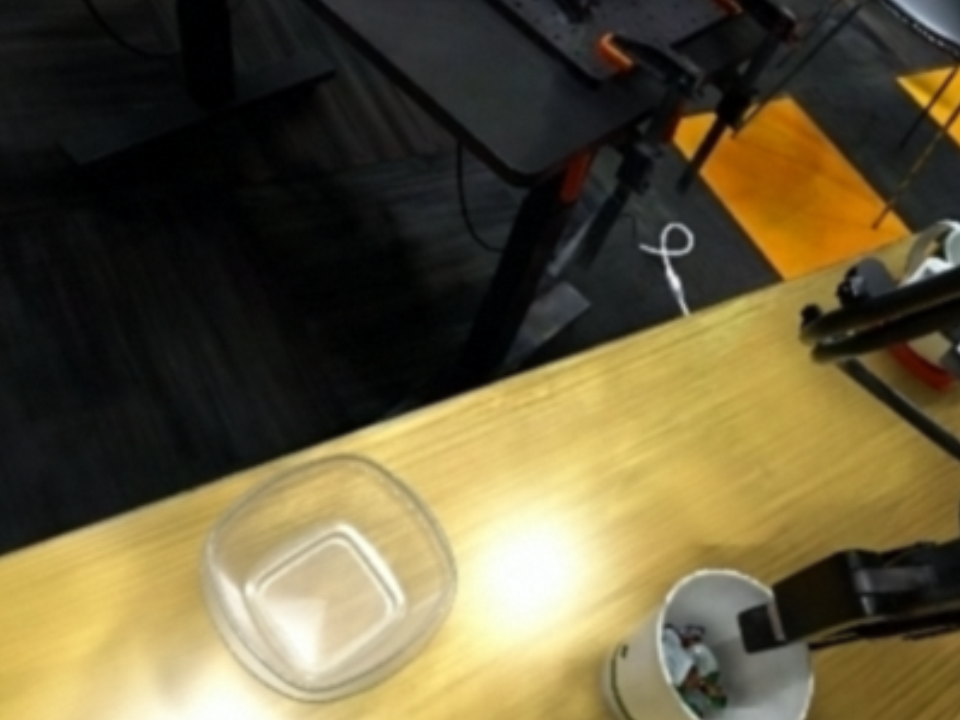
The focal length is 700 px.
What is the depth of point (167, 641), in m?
0.382
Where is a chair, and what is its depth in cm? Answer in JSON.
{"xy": [908, 15], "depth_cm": 168.9}
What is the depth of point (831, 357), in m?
0.149
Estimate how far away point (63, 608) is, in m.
0.376
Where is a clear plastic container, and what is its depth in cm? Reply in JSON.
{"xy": [285, 588], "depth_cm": 40.9}
